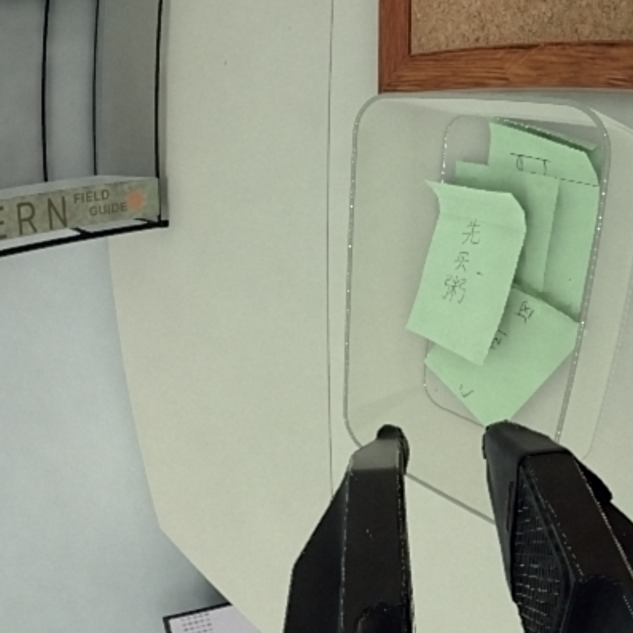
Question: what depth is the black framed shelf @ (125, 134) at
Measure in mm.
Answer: 483 mm

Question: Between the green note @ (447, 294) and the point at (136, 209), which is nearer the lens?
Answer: the green note @ (447, 294)

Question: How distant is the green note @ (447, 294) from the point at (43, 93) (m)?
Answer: 0.523 m

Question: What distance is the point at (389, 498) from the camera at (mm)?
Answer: 67 mm

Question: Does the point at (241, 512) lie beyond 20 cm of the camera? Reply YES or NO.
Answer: YES

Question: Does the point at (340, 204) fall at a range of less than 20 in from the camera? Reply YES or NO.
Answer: YES

